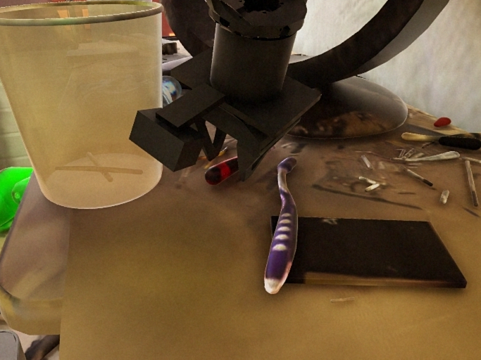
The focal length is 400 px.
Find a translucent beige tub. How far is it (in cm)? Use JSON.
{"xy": [86, 92], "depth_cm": 29.5}
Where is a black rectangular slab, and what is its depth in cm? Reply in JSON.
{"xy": [390, 259], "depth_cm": 27.8}
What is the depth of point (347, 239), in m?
0.298
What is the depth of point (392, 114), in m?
0.490
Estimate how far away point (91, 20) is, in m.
0.271
